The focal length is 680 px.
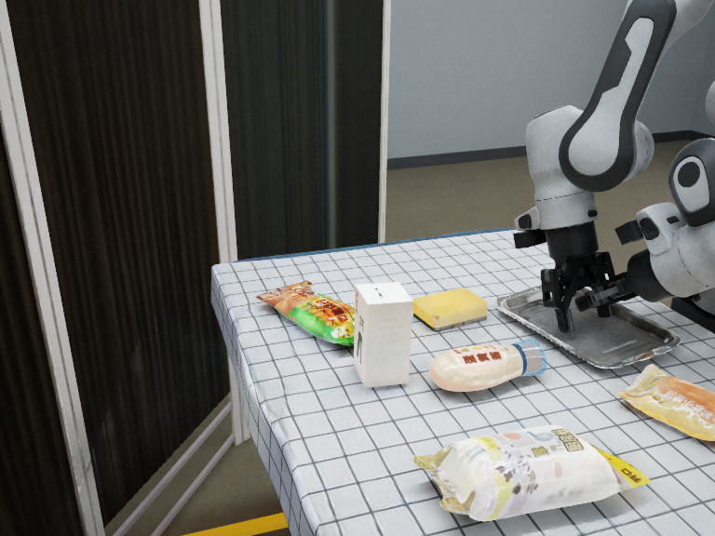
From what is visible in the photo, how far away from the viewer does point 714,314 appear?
111.9 cm

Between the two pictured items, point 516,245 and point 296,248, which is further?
point 296,248

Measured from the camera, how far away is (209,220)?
1.65 meters

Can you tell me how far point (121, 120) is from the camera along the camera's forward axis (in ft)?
4.19

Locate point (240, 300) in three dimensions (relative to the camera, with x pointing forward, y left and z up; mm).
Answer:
(1176, 203, -56)

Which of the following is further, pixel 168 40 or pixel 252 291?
pixel 168 40

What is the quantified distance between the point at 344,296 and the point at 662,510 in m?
0.62

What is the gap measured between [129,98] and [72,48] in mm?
173

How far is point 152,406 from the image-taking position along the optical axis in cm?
150.7

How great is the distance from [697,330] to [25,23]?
115.6 cm

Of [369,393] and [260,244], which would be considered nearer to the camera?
[369,393]

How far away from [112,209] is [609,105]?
897 millimetres

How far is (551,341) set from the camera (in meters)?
1.05

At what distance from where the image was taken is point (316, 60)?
1.72 metres

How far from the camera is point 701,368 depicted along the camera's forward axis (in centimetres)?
98.2

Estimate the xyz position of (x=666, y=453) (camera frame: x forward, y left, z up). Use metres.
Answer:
(0.808, -0.369, -0.222)

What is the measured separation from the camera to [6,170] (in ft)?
3.38
